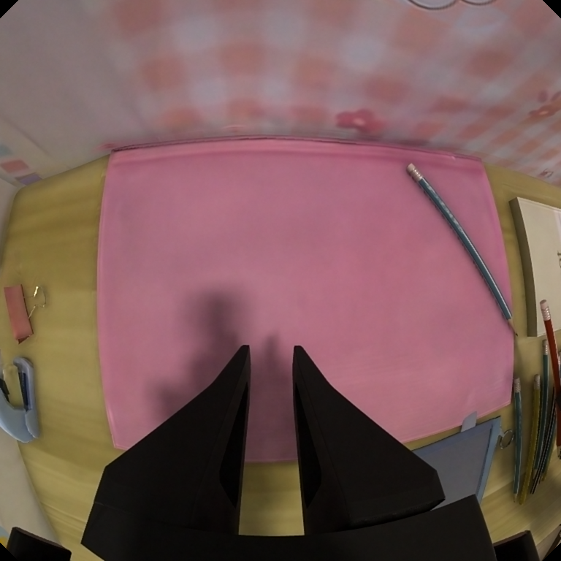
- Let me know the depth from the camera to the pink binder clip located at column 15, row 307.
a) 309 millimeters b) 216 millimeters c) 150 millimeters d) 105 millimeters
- c
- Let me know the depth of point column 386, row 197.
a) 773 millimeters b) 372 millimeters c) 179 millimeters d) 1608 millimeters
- c
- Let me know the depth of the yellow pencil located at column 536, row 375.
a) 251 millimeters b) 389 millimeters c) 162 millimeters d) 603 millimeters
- c
